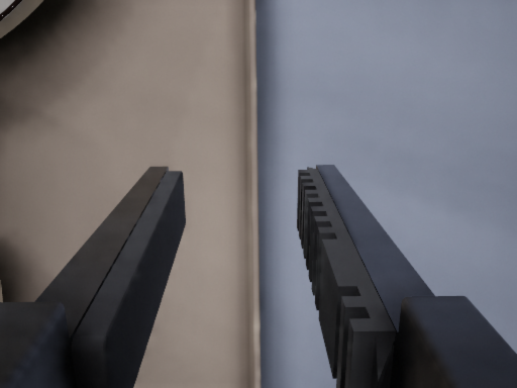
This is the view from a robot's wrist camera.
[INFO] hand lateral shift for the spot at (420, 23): Right 60mm.
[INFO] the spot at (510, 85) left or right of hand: Right.
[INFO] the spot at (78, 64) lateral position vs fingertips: Left 64mm.
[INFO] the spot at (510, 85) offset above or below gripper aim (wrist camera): Up 14mm.
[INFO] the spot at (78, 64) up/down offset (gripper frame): Up 18mm.
